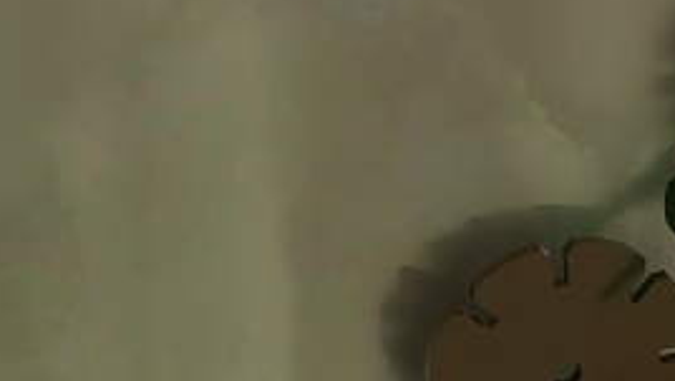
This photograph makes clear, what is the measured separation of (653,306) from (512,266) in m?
0.018

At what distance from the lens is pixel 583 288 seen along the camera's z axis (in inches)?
8.21

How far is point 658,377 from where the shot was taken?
0.215 metres

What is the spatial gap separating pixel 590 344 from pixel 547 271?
11mm

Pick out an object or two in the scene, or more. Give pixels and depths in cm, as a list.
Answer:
- brown snowflake block (517, 296): 20.7 cm

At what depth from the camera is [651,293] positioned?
210 millimetres

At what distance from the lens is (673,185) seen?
0.709ft

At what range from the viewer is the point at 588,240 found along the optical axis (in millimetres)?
207

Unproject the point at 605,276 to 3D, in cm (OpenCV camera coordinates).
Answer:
(3.0, 1.0, 20.8)

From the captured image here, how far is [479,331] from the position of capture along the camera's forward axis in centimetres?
20.8

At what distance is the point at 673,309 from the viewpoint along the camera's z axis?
0.694 feet

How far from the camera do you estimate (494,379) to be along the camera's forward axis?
21.1cm

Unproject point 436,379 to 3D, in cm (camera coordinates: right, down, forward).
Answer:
(1.1, 2.1, 21.0)
